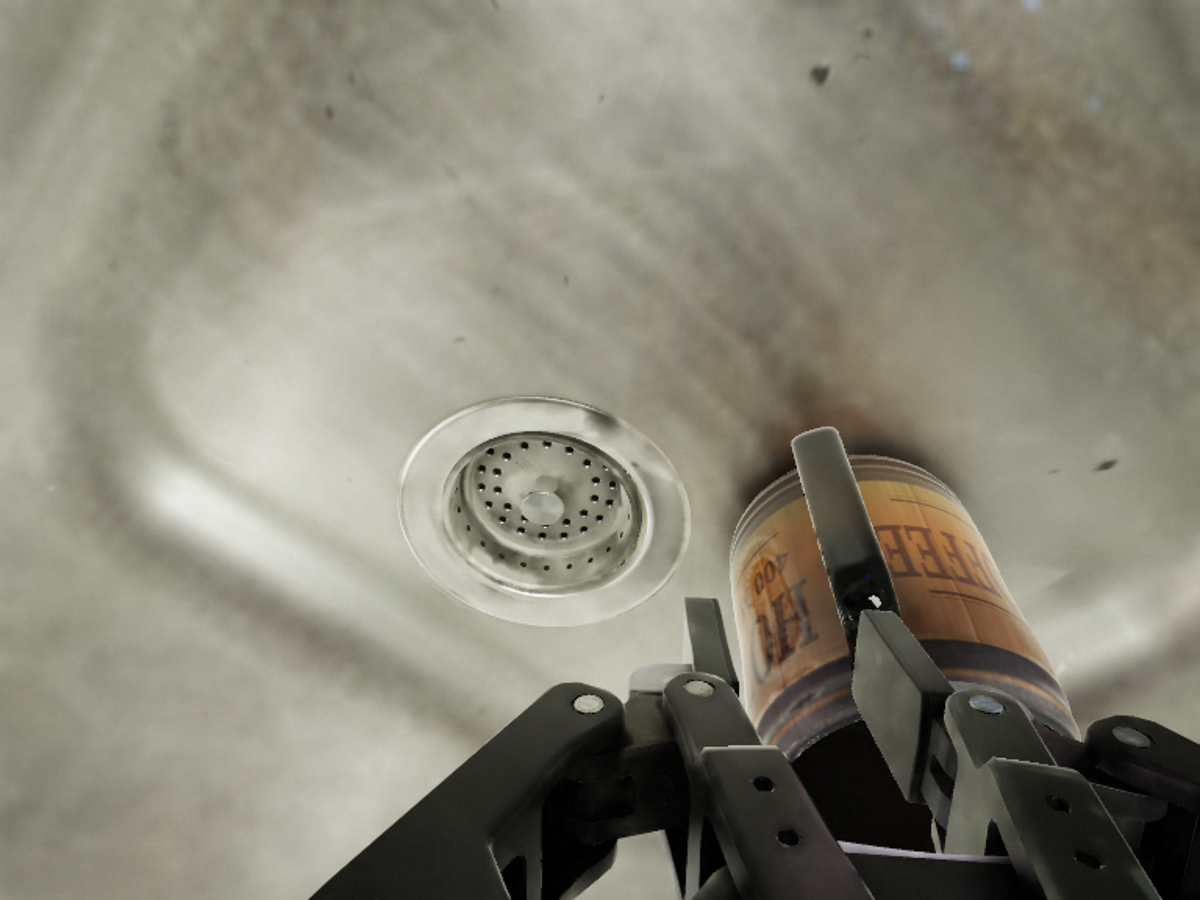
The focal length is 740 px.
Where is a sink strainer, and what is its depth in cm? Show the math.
Pixel: (528, 486)
Edges: (442, 510), (640, 510)
Span in the image = 640 - 442 = 198 px
True span ≈ 8.2 cm
Distance from the camera = focal length * true span / span in the image = 740 * 8.2 / 198 = 30.6 cm
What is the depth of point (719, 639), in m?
0.143
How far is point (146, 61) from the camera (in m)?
0.191
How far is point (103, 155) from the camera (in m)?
0.207
